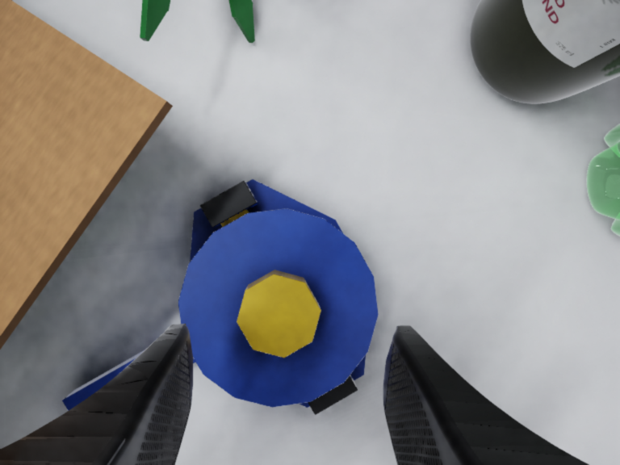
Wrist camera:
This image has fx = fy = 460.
- Going by depth from the camera, is the blue round toy at (252, 329) the nearer one relative to the point at (168, 303)? Yes or no?
- yes
- Checking: how far is the point at (425, 306) from my camera right now in inches?
- It's roughly 8.4 inches from the lens.
- If you measured straight from the blue round toy at (252, 329) to the palm tree at (150, 20) with a ruler, what would you get in inches?
- Somewhere around 4.2 inches.
- Find the distance between the point at (43, 223) and the point at (425, 306). (in inches)
- The distance is about 6.2 inches.
